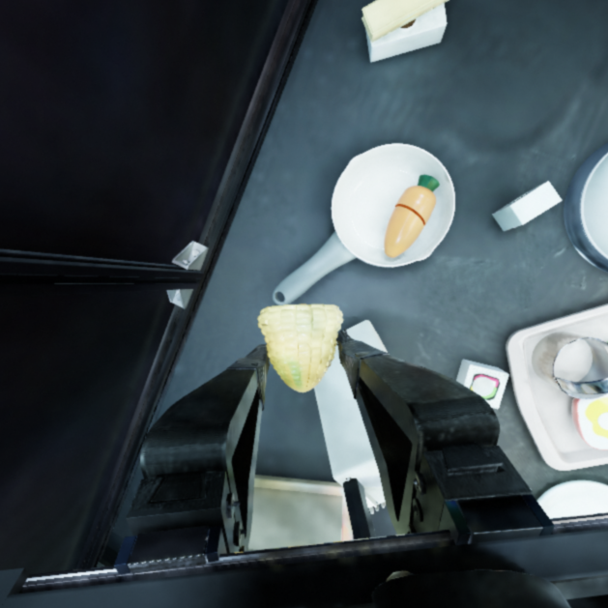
In camera coordinates, the toy knife seen at (353,485) has a depth of 207 mm.
The difference in camera distance, the white sushi slice seen at (539,201) minus the spot at pixel (105,9), is 101 mm.
The distance from the camera to the spot at pixel (82,304) is 233 mm.
Comparing the spot at pixel (310,79) and the spot at pixel (76,19), the more distant object is the spot at pixel (310,79).
The camera is separated from the spot at pixel (52,291) by 178 mm.
The estimated depth of the yellow corn seen at (289,348) from the camera is 131 mm.
Given the spot at pixel (51,39) and the spot at pixel (451,97), the farther one from the lens is the spot at pixel (451,97).
Taking depth into account, the yellow corn seen at (289,348) and the toy knife seen at (353,485) are 136 mm apart.
